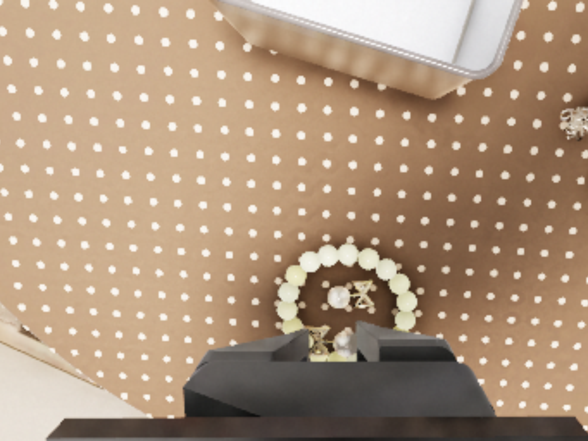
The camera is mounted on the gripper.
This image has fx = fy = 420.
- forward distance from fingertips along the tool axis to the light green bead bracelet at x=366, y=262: 24 mm.
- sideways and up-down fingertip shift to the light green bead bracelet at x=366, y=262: 16 mm right / 28 mm up.
